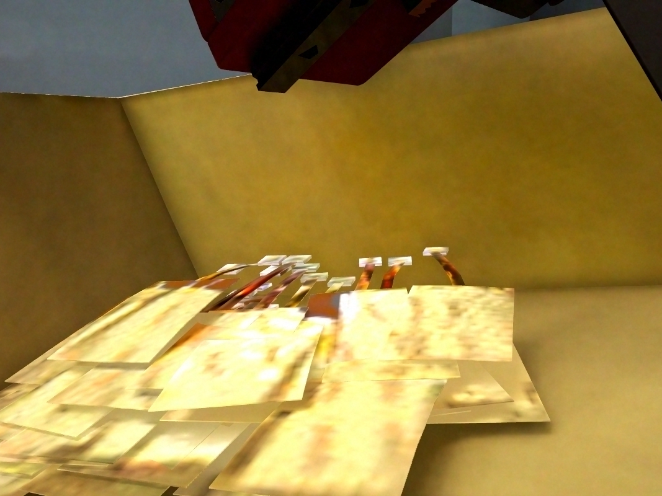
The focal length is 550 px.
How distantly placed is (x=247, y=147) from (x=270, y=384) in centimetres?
11.2

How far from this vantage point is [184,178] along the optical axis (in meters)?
0.191

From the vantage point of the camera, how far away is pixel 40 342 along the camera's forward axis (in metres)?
0.130

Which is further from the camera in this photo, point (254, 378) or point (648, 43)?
point (254, 378)

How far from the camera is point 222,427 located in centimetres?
9.0

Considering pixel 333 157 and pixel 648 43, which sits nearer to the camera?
pixel 648 43

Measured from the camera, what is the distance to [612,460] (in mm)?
79

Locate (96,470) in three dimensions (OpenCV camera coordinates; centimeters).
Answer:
(-3.4, 3.3, 8.2)

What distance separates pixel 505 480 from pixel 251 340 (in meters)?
0.051

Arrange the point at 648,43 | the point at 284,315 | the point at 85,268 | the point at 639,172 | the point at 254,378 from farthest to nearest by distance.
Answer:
the point at 639,172, the point at 85,268, the point at 284,315, the point at 254,378, the point at 648,43

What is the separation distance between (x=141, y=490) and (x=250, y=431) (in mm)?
22

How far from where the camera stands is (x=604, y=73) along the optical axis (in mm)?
164

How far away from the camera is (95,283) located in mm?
153

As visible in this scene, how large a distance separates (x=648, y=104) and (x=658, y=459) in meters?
0.124

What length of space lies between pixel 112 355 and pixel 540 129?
0.138 metres

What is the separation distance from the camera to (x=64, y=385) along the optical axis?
0.104 meters

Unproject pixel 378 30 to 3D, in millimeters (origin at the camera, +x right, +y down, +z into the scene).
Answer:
(10, -46, 116)

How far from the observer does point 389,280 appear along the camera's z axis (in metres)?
0.143

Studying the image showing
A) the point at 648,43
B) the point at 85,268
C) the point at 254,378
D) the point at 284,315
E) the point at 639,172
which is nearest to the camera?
the point at 648,43

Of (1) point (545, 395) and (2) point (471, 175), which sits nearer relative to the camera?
(1) point (545, 395)

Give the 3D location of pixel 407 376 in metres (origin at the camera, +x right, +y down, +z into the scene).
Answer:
(0.013, 0.021, 0.091)

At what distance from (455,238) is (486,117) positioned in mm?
42

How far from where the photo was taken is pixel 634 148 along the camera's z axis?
0.553ft
